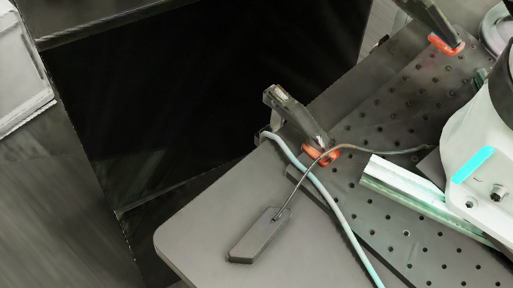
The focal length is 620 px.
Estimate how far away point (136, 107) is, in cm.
91.2
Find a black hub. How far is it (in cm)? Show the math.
Pixel: (267, 227)
Endpoints: (250, 227), (269, 243)
Apparent span = √((269 − 250)² + (243 − 227)²) = 25 px
Actual span ≈ 2.5 cm
Depth = focal length × actual span / apparent span = 620 × 2.5 / 25 = 62.0 cm
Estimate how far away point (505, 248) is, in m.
0.611
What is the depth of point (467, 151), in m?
0.590
